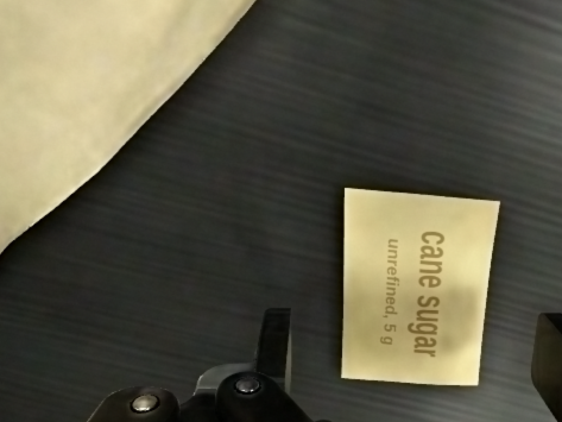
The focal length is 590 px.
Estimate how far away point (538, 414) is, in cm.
20.3
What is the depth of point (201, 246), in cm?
18.0
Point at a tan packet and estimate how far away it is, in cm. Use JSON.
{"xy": [404, 288], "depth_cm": 18.0}
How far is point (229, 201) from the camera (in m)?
0.177
